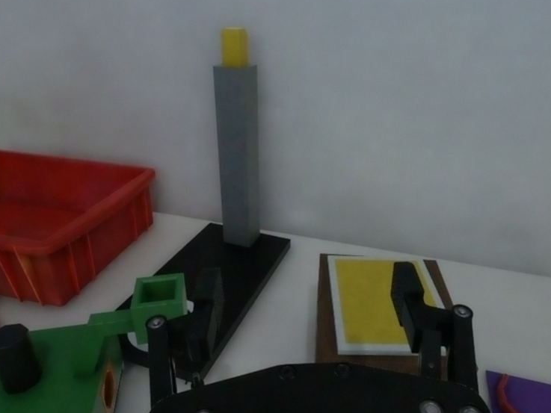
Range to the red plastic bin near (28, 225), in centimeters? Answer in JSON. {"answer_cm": 52.1}
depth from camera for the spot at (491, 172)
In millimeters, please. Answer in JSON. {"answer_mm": 400}
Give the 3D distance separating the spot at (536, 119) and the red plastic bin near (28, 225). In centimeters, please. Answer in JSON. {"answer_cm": 56.7}
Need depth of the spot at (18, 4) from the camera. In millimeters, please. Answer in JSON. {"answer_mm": 483}
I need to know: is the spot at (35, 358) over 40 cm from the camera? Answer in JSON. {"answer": false}
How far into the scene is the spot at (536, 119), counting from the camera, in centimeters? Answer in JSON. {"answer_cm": 36.6}
